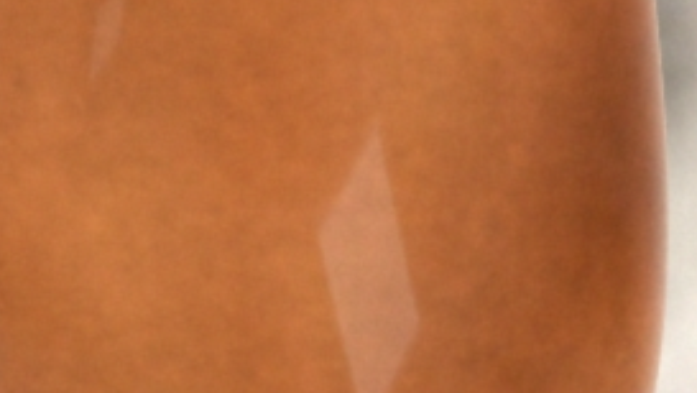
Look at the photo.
Operator: Tell me the distance from the viewpoint to pixel (14,345).
Robot: 12.6 centimeters
Operator: Looking at this photo, what's the depth of pixel (555,228)?
Robot: 12.3 centimeters
Operator: Tell me how far into the scene pixel (190,299) sits, measured from the camera.
Robot: 11.8 centimeters
Operator: Compute the depth of pixel (103,3) in camera coordinates.
Robot: 11.5 centimeters
Operator: What's the distance between pixel (8,310) and pixel (555,228)?
Robot: 4.4 centimeters
Operator: So how far is pixel (190,299) from pixel (14,345)?
Robot: 1.8 centimeters
Operator: How far off is pixel (190,207) from pixel (103,3)?
Robot: 1.6 centimeters
Operator: Where along the depth axis is pixel (585,100), counting from the camera?
Robot: 12.3 centimeters
